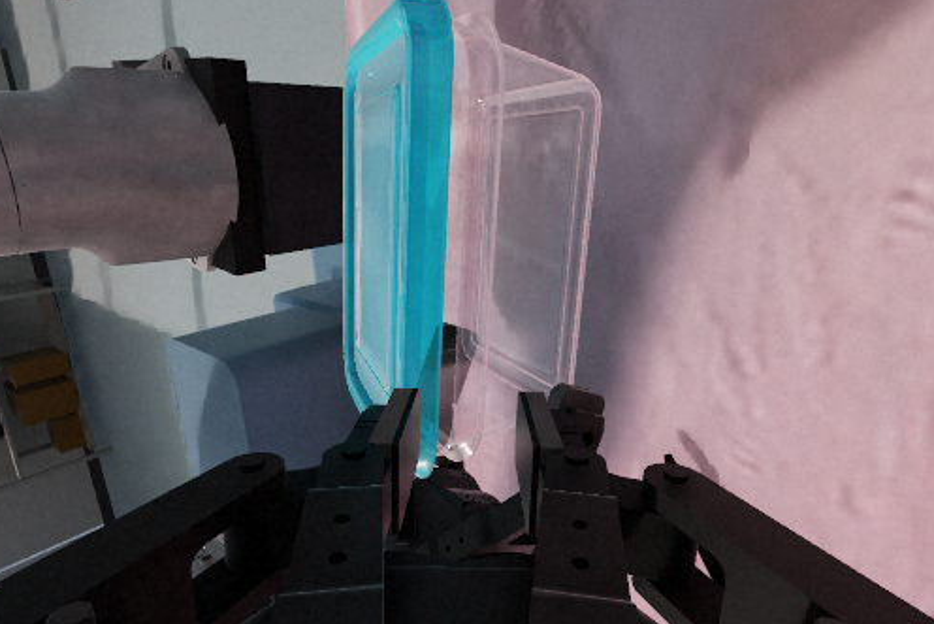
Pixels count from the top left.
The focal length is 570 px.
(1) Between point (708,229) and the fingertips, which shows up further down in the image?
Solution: The fingertips
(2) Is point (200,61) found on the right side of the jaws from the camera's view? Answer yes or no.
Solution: No
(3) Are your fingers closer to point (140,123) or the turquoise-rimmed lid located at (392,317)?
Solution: The turquoise-rimmed lid
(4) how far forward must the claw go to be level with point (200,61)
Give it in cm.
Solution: 33.1 cm
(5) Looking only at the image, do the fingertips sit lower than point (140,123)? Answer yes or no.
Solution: Yes
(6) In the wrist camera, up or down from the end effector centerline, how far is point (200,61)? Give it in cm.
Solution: 15.5 cm up
